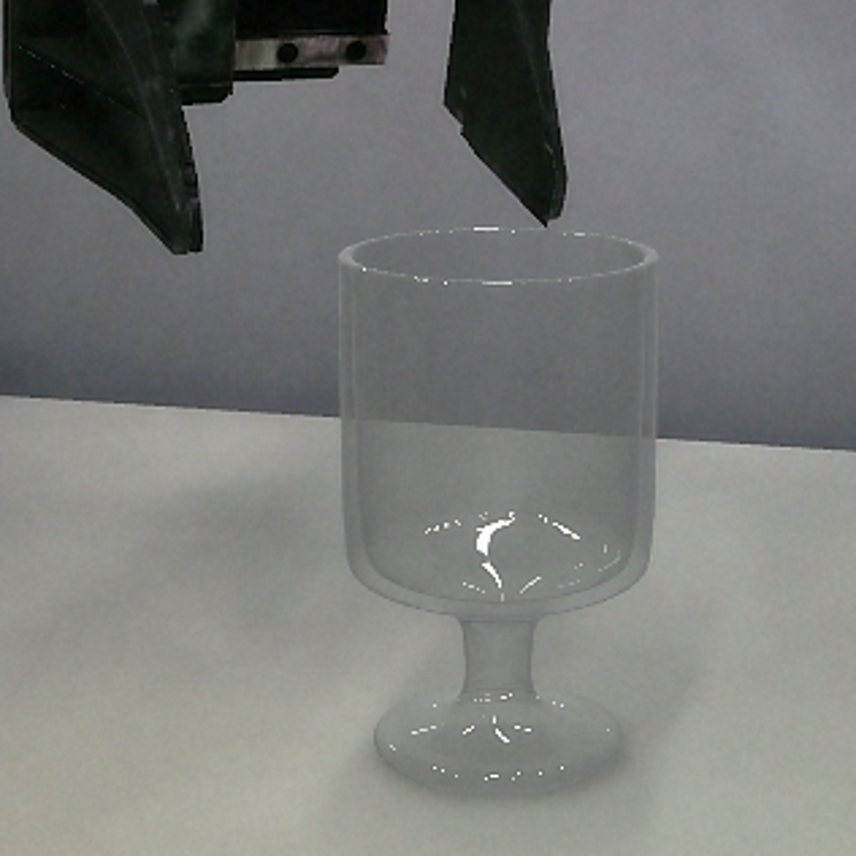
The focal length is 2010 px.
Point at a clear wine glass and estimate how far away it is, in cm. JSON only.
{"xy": [513, 329], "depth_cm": 39.7}
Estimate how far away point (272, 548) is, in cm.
59.9
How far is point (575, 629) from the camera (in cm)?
53.3
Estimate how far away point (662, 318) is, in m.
0.774
